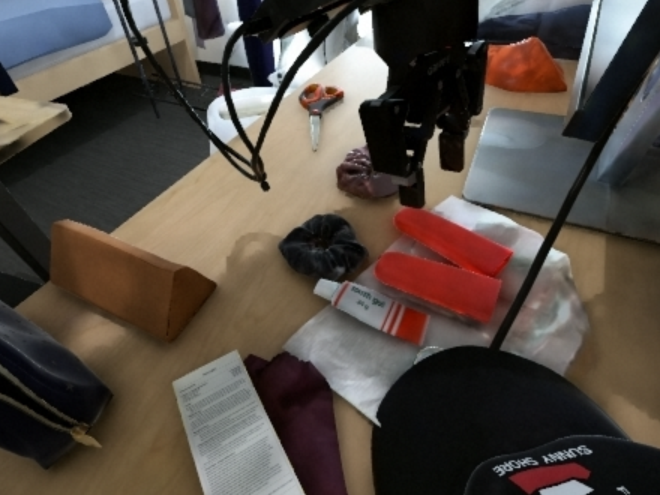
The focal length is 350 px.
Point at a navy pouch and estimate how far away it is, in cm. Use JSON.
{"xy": [48, 390], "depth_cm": 21.5}
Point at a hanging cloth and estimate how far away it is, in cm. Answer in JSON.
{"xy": [204, 17], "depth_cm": 170.4}
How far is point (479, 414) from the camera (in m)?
0.212
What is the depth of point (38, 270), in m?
1.058
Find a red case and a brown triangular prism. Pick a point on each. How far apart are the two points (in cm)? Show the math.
Red case: at (495, 257), depth ≈ 32.1 cm
Brown triangular prism: at (116, 288), depth ≈ 32.0 cm
Gap across the image ≈ 35.0 cm
Depth gap = 32.1 - 32.0 = 0.1 cm
Straight-line distance = √(gap across the image² + depth gap²) = √(35.0² + 0.1²) = 35.0 cm
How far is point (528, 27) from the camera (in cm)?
65.6
